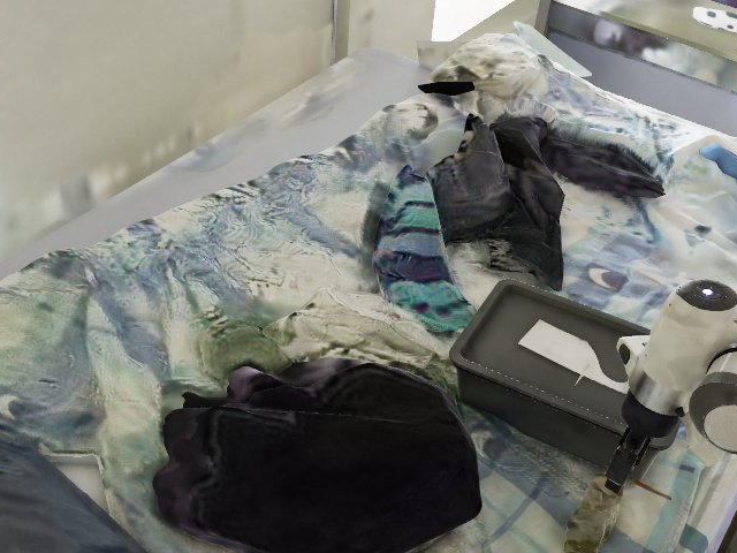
Question: When you look at this picture and think about how far things are from the camera, which would you say is nearer, the black cloth seen at (x=309, y=421) or the teal striped cloth seen at (x=410, y=249)? Format: JSON
Answer: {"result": "black cloth"}

Question: need distance the cream cardigan seen at (x=484, y=68) to the teal striped cloth seen at (x=410, y=249)
Report lengths in m. A rough figure will do. Format: JSON
Answer: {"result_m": 0.7}

Question: Is it the case that the dark grey box lid seen at (x=518, y=372) is closer to the camera than the dark grey jacket seen at (x=510, y=240)? Format: JSON
Answer: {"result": true}

Question: What distance separates the spot at (x=377, y=459) from the camera? Report lengths in m. A rough figure will do. Format: JSON
Answer: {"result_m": 1.3}

Question: The spot at (x=666, y=260) or the spot at (x=525, y=32), which one's closer? Format: JSON
Answer: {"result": "spot at (x=666, y=260)"}

